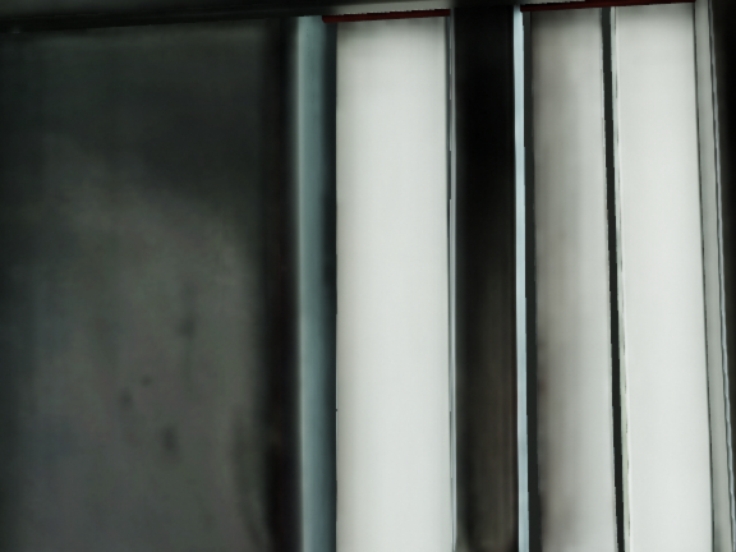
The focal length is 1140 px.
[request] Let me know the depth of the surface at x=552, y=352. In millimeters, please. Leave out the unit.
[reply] 186
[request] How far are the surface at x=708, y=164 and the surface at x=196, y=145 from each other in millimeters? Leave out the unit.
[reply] 83
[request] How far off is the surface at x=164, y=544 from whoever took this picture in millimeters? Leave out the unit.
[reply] 181
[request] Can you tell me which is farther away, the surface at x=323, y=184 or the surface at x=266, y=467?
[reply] surface at x=323, y=184
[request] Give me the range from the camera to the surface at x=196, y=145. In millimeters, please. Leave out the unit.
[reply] 189
